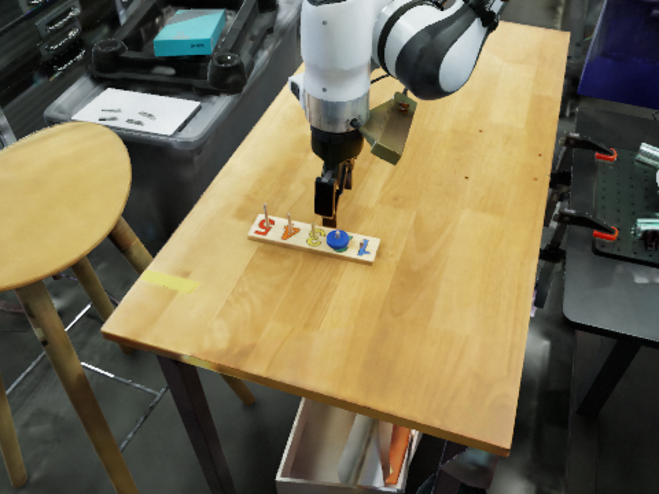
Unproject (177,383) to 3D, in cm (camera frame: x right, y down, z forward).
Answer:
(-25.5, 23.1, 103.0)

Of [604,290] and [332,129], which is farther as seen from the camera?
[604,290]

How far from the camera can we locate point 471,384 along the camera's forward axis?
2.673 ft

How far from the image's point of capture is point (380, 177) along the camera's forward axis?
1.123m

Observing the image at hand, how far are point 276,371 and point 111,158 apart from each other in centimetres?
51.8

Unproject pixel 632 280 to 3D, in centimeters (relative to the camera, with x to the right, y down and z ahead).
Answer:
(48.9, 5.4, 93.5)

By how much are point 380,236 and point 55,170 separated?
1.926 ft

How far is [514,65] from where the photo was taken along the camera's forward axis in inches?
55.41

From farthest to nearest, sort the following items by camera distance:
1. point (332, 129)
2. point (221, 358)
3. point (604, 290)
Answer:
point (604, 290) → point (221, 358) → point (332, 129)

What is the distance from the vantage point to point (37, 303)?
0.981 m

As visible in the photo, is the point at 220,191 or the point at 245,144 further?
the point at 245,144

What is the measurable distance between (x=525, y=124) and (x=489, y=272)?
442 millimetres

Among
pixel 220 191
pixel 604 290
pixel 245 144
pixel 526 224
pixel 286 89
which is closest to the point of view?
pixel 604 290

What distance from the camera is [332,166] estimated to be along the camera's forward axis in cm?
83.2

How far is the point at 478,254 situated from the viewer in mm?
983

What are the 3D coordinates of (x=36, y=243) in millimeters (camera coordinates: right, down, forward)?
(-460, -5, 977)

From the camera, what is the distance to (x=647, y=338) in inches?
33.78

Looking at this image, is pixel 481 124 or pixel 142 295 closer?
pixel 142 295

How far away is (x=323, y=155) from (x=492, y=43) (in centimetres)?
87.0

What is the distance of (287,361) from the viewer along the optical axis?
2.782 feet

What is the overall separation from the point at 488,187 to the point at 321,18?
540 millimetres

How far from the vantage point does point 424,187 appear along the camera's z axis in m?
1.103

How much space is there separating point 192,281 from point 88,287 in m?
0.583
